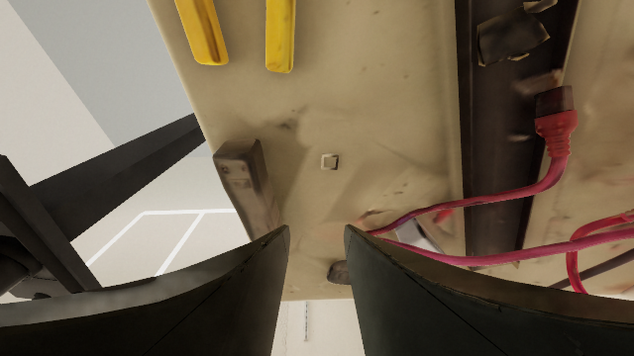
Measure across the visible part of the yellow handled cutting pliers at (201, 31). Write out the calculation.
Real size ≈ 1.7 cm
Opposite edges: (186, 36), (219, 26)
Size in the image = √((219 - 186)² + (36 - 26)²) = 34 px
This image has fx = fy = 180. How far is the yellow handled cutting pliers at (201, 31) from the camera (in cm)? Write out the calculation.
Distance = focal length · real size / size in the image = 180 · 1.7 / 34 = 9.0 cm
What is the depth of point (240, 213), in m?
0.142
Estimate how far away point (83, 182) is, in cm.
24.2
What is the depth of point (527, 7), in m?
0.088
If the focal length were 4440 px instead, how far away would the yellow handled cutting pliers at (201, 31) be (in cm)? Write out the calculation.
Distance = focal length · real size / size in the image = 4440 · 1.7 / 34 = 222.0 cm
